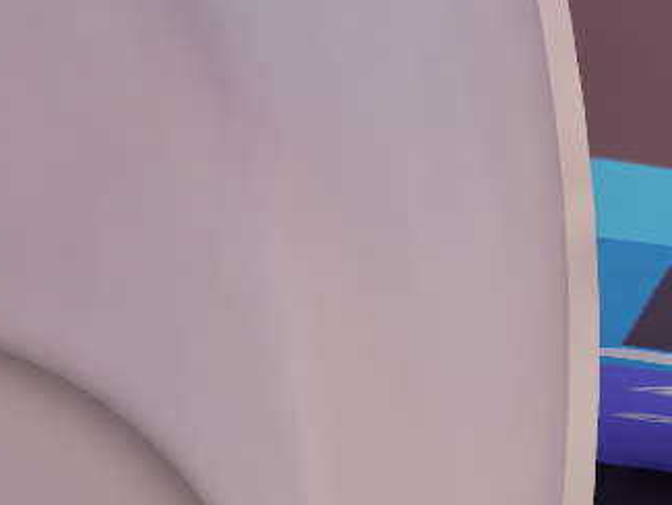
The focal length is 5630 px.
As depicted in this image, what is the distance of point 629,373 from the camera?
0.756 meters

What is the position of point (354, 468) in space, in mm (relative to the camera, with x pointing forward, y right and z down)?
(707, 2, 27)

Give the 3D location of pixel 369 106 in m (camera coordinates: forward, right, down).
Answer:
(0.633, 0.004, -0.016)

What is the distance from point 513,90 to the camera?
53.2 cm

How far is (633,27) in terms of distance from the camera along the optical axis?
0.683 meters

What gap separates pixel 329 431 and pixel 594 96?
66mm

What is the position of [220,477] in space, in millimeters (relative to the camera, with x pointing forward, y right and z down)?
(801, -16, 32)

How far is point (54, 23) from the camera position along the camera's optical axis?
723 millimetres

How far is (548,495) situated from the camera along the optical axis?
0.506 metres

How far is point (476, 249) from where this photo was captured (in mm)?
576

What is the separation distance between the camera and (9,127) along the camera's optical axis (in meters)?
0.756

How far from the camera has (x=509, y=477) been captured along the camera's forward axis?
0.546m

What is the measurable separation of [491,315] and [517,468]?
32 millimetres

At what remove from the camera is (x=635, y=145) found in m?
0.682
